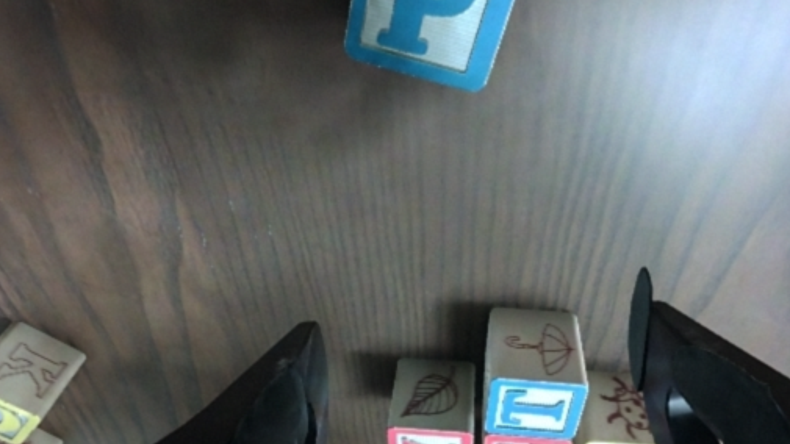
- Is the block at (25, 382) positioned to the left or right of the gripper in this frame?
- Left
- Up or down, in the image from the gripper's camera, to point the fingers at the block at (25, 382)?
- Down
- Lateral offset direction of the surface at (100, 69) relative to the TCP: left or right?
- Left
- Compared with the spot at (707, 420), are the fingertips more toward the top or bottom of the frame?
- Top
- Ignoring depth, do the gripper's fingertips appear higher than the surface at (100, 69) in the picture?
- No
